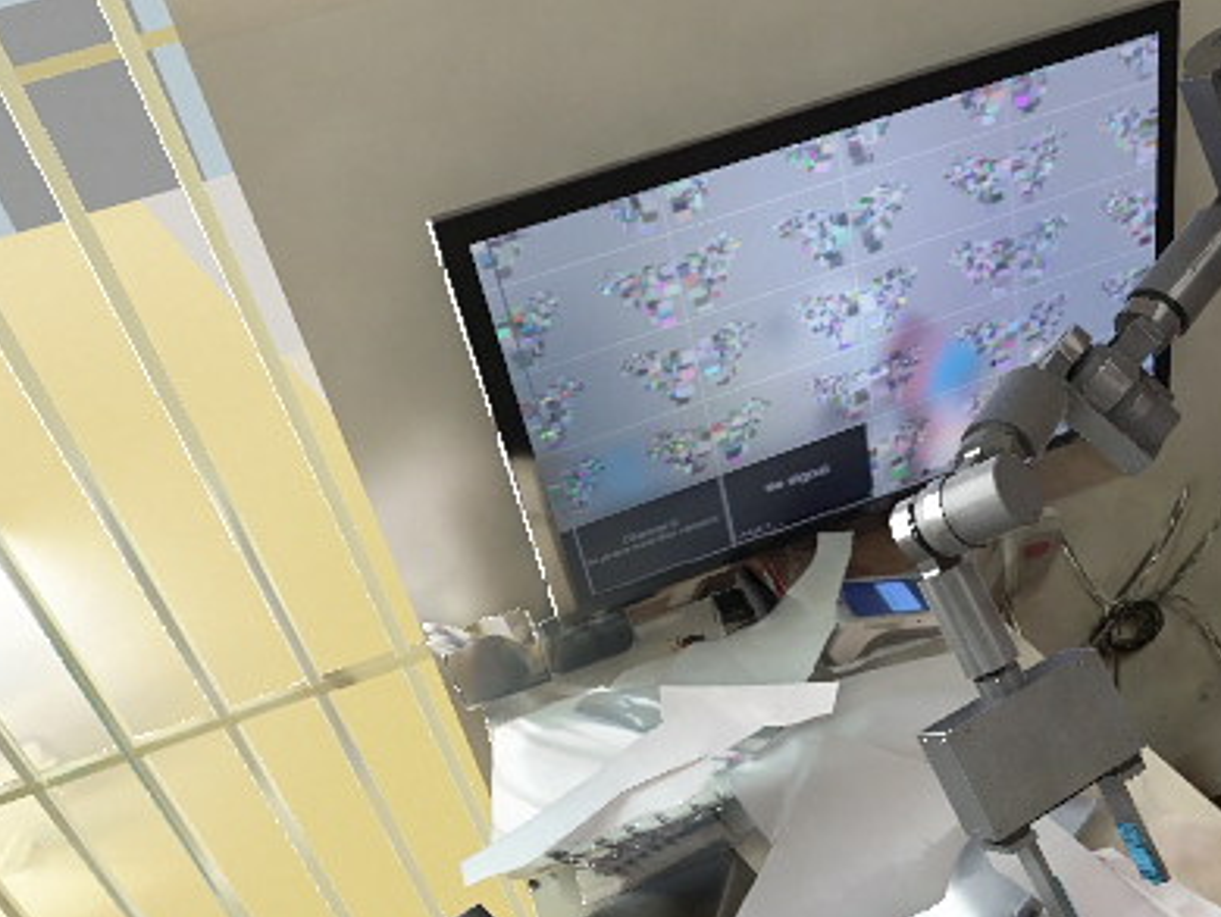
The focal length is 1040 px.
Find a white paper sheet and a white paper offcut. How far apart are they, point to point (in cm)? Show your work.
White paper sheet: pixel (875, 815), depth: about 87.5 cm
White paper offcut: pixel (652, 755), depth: about 97.9 cm
Gap in the image plane: about 18.8 cm
Depth gap = 97.9 - 87.5 = 10.4 cm
Distance = sqrt(gap in the image plane^2 + depth gap^2) = sqrt(18.8^2 + 10.4^2) = 21.5 cm
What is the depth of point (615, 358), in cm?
103.7
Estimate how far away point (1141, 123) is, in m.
1.109
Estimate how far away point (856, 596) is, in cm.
109.5
